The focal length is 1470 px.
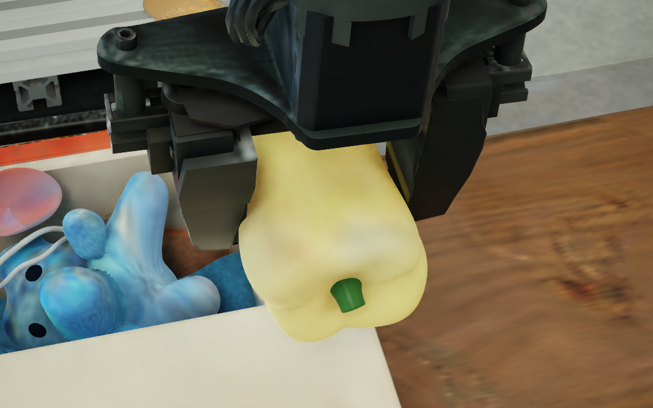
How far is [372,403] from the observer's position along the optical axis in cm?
39.0

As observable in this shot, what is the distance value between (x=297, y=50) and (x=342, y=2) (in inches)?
0.77

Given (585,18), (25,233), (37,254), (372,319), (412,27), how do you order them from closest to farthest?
1. (412,27)
2. (372,319)
3. (37,254)
4. (25,233)
5. (585,18)

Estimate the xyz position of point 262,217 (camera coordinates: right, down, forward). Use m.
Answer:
(-0.015, 0.003, 0.341)

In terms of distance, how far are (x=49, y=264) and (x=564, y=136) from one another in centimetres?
23.6

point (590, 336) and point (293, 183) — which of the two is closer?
point (293, 183)

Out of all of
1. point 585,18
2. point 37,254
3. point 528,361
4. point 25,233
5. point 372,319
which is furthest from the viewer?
point 585,18

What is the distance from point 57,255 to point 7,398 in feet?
0.25

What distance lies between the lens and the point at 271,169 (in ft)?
1.15

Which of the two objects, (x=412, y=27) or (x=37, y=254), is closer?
(x=412, y=27)

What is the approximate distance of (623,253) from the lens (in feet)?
1.83

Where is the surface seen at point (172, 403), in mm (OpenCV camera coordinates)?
(-41, 53, 391)

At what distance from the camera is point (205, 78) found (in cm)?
30.9

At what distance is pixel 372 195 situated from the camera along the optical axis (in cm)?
34.4

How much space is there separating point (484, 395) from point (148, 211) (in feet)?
0.46

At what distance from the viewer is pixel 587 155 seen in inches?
23.27

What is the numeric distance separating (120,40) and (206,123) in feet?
0.08

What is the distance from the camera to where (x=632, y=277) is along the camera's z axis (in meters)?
0.55

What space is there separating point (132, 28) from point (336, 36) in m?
0.06

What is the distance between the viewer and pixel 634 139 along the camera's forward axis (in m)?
0.60

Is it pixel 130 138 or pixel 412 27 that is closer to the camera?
pixel 412 27

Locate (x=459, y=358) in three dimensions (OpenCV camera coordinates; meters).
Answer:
(0.047, 0.055, 0.524)

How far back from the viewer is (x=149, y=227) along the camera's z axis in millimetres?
462
